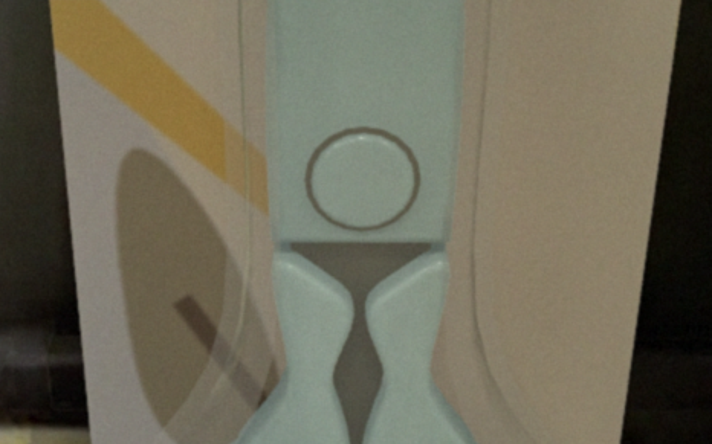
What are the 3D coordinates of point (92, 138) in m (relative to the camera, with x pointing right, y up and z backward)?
(-0.042, 0.013, -0.206)

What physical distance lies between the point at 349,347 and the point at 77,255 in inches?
1.89

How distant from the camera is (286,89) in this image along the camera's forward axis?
7.69 inches

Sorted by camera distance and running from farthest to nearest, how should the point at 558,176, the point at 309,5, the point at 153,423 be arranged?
the point at 153,423
the point at 558,176
the point at 309,5

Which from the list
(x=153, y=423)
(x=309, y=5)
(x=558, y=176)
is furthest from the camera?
(x=153, y=423)

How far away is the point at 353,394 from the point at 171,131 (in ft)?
0.184

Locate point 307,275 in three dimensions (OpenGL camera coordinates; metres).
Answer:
(-0.008, -0.009, -0.209)

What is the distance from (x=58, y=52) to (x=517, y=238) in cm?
8.0

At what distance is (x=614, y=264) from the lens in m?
0.219

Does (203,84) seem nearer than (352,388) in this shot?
Yes

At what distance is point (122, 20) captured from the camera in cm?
19.7

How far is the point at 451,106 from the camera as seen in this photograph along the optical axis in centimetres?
19.7

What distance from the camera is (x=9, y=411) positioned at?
52.2 centimetres

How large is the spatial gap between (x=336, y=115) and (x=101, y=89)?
37 millimetres

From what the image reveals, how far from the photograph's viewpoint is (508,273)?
0.720 feet

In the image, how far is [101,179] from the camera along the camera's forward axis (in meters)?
0.209

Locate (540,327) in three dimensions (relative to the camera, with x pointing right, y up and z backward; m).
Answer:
(0.031, -0.018, -0.224)

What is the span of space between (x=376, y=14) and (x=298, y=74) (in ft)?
0.048

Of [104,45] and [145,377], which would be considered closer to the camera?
[104,45]

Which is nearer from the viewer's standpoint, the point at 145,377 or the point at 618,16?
the point at 618,16

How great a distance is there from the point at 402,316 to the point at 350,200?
2.3cm

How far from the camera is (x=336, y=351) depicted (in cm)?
21.5

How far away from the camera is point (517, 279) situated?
220mm
